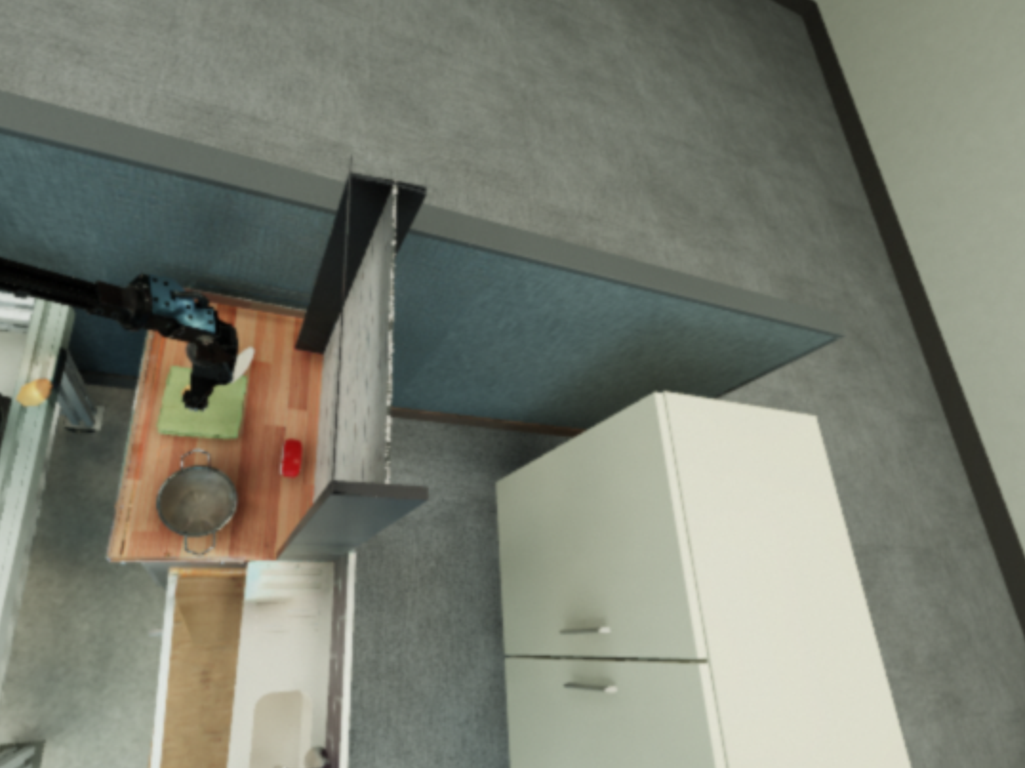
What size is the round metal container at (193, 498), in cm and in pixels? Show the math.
Actual size: about 9.9 cm
Edges: (173, 474), (220, 529)
Size in pixels = sqrt((220 - 173)^2 + (529 - 474)^2) = 72 px
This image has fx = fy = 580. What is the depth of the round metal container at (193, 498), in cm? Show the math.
Depth = focal length * actual size / size in pixels = 580 * 9.9 / 72 = 79.8 cm
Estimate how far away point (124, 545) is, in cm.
74.4
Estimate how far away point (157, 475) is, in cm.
78.8
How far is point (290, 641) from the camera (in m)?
0.783
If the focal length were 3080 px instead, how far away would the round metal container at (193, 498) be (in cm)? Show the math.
Depth = focal length * actual size / size in pixels = 3080 * 9.9 / 72 = 423.5 cm
